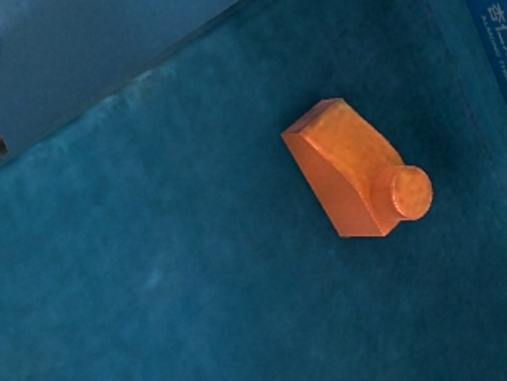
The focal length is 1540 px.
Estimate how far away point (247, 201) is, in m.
0.747
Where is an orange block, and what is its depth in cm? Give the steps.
Pixel: (345, 172)
Opposite edges: (321, 99), (395, 226)
Size in pixels = √((395 − 321)² + (226 − 99)²) = 147 px
Physical size ≈ 7.3 cm
Depth = focal length × physical size ÷ size in pixels = 1540 × 7.3 ÷ 147 = 76.5 cm
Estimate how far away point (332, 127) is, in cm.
75.4
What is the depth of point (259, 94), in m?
0.755
